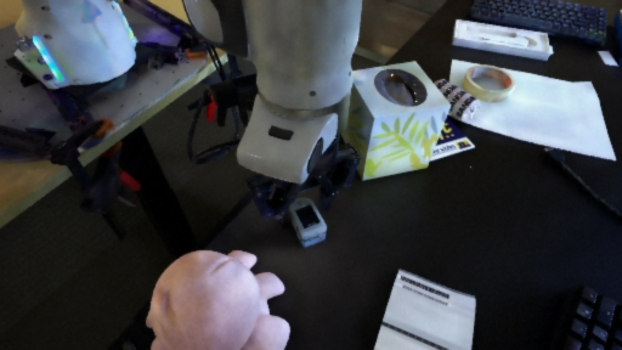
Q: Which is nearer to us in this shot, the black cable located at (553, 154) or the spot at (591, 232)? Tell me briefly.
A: the spot at (591, 232)
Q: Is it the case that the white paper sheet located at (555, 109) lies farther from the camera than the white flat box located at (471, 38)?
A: no
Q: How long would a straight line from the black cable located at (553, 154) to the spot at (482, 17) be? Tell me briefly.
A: It's about 476 millimeters.
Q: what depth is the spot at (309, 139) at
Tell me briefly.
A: 305 millimeters or so.
